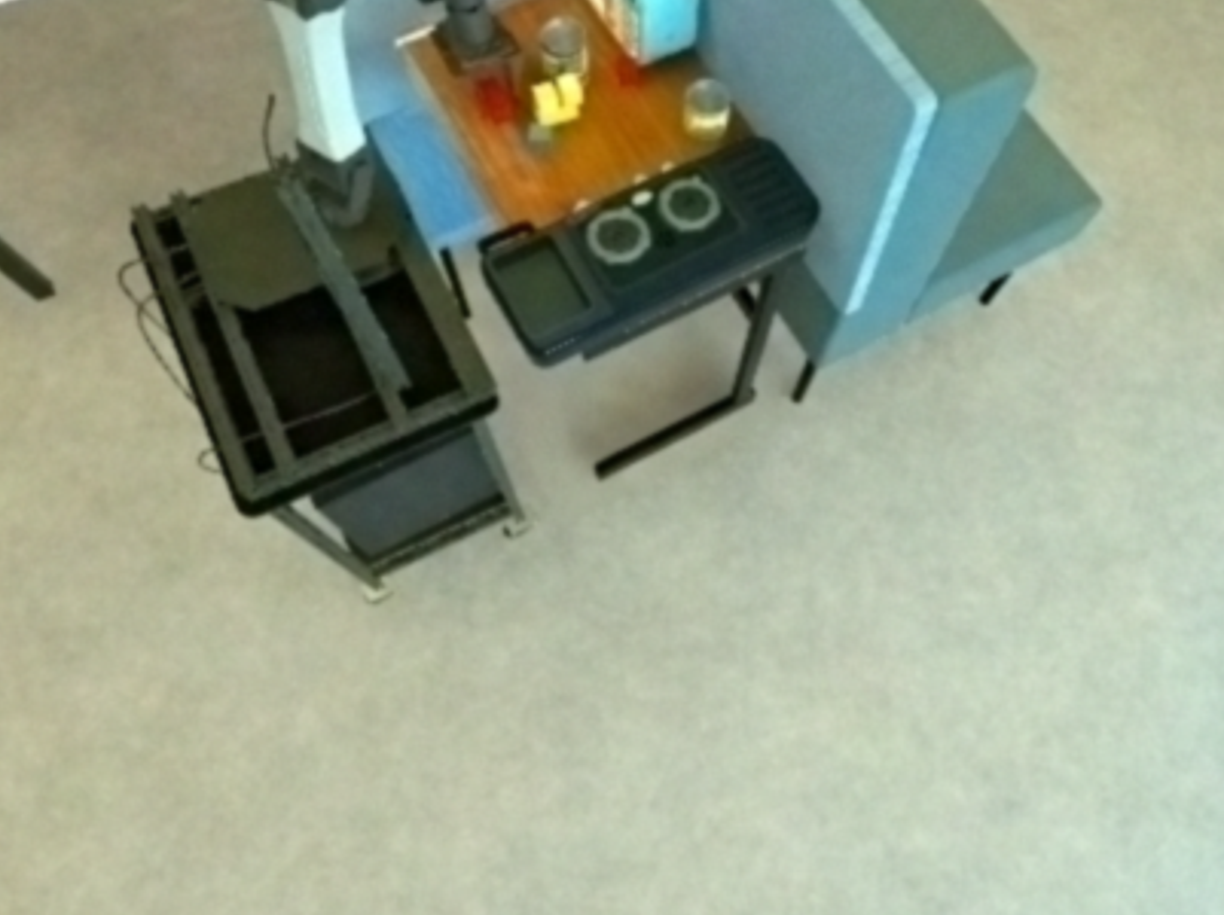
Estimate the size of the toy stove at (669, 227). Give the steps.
True size: about 46.8 cm
Edges: (501, 310), (793, 167)
Size in the image = sqrt((793 - 501)^2 + (310 - 167)^2) = 325 px
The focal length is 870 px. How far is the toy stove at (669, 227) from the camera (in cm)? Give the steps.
Depth = focal length * true size / size in the image = 870 * 46.8 / 325 = 125.3 cm
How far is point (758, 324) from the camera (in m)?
1.545
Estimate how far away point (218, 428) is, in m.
1.099
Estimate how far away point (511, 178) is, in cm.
127.0
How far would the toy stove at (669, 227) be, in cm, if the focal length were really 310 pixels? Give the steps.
Depth = focal length * true size / size in the image = 310 * 46.8 / 325 = 44.6 cm
